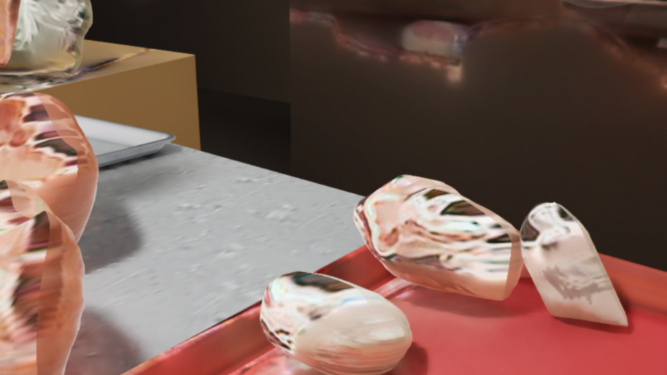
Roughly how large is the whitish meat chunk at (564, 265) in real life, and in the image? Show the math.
Actual span: about 10.2 cm
Opposite edges: (536, 205), (590, 320)
Apparent span = sqrt((590 - 536)^2 + (320 - 205)^2) = 127 px
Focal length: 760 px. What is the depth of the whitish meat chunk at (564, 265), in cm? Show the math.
Depth = focal length * actual span / apparent span = 760 * 10.2 / 127 = 61.0 cm
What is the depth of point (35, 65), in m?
1.59
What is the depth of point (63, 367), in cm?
51.5
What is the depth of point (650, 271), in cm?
64.1
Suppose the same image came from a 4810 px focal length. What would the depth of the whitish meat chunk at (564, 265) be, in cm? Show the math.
Depth = focal length * actual span / apparent span = 4810 * 10.2 / 127 = 386.3 cm
